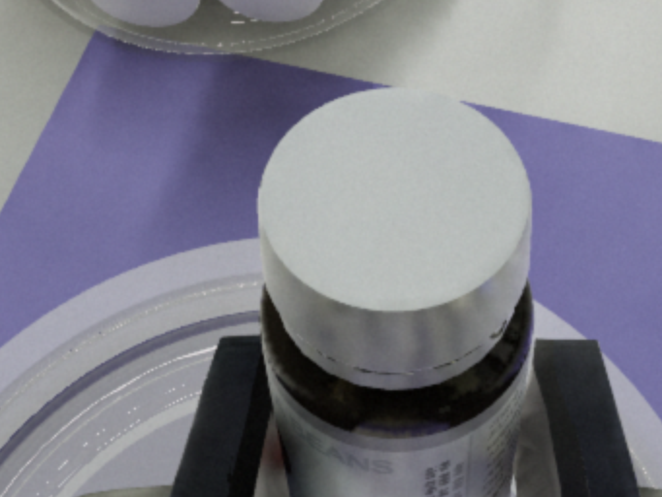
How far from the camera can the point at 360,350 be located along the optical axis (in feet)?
0.37

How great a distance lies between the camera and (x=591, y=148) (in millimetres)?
260

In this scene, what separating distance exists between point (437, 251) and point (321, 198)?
0.033 ft

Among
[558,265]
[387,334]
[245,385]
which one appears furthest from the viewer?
[558,265]

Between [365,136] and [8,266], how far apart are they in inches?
6.31

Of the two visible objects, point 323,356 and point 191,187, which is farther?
point 191,187

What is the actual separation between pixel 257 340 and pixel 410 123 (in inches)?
1.64

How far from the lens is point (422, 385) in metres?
0.12

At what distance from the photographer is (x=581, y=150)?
260 millimetres

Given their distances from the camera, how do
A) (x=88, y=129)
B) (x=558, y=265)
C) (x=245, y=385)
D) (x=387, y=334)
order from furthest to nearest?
1. (x=88, y=129)
2. (x=558, y=265)
3. (x=245, y=385)
4. (x=387, y=334)

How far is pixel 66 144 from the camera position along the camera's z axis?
27.6 cm

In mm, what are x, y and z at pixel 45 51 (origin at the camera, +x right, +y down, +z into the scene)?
(-55, -38, 288)

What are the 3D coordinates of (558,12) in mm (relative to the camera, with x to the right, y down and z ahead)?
(43, -45, 276)

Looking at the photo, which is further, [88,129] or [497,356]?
[88,129]

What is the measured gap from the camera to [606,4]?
27.6cm

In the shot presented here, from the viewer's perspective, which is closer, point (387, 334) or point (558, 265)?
point (387, 334)

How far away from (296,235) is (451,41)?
0.17m

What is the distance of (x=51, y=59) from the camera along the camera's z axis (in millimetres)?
287

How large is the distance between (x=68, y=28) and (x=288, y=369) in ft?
0.59

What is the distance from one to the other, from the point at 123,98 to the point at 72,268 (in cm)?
3.6

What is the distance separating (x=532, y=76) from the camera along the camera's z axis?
270mm

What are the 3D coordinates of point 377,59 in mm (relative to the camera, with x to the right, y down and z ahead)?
(9, -36, 277)

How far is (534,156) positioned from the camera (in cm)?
26.1
